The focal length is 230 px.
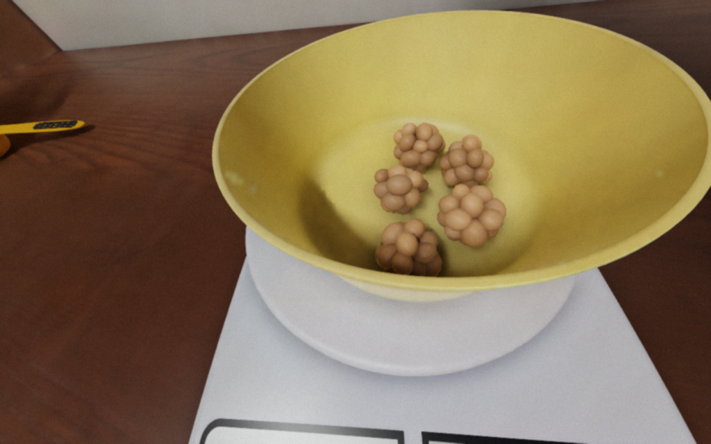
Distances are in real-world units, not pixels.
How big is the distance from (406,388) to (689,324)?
12.1 cm

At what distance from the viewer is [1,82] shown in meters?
0.485

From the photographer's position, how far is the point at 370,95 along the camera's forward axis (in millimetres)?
117

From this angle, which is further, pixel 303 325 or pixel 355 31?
pixel 355 31

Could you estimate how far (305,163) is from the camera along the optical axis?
4.31 inches

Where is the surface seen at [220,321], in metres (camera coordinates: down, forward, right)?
(0.053, 0.124, -0.072)

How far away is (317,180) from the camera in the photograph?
0.371 feet

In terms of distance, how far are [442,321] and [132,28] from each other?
2.495ft

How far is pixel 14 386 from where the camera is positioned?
4.76 inches

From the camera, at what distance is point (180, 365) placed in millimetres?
115

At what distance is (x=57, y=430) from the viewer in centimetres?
10.6

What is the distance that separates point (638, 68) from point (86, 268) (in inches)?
11.23

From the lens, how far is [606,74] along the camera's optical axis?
6.8 centimetres

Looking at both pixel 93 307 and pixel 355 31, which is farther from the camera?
pixel 93 307

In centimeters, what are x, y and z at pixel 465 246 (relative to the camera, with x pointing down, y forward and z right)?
(0.9, 8.4, 4.0)

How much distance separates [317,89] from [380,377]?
4.70 inches

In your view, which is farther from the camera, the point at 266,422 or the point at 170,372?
the point at 170,372
